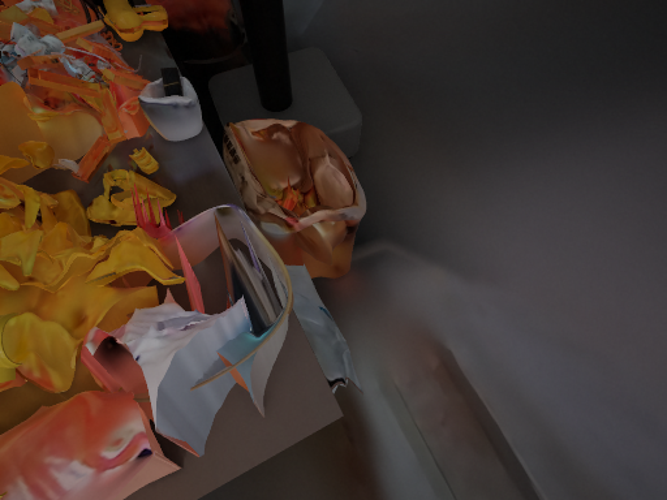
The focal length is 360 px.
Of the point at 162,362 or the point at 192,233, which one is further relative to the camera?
the point at 192,233

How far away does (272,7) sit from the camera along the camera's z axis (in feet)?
3.415

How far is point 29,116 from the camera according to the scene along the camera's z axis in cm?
64.5

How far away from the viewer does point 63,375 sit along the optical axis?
46.3 centimetres

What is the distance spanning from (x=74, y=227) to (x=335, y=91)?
110.0 cm

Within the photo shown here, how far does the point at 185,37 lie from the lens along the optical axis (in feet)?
4.232

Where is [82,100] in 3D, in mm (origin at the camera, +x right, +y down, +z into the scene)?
(-520, -309, 739)

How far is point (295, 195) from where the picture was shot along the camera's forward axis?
1.168 m

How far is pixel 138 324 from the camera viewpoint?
49.3 centimetres

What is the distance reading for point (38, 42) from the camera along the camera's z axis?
671mm

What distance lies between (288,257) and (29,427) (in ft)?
2.421

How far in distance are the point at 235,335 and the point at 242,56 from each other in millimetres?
1376

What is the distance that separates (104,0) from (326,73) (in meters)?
0.832

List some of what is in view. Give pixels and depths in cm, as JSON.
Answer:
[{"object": "yellow plastic toy", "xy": [164, 197], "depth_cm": 71.7}, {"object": "white rounded container", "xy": [163, 115], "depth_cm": 72.4}]

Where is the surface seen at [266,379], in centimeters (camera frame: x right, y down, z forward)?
(-10.9, 21.1, 58.1)

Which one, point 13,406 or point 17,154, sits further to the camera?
point 17,154

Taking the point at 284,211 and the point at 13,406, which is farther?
the point at 284,211

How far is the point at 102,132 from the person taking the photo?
74.1 cm
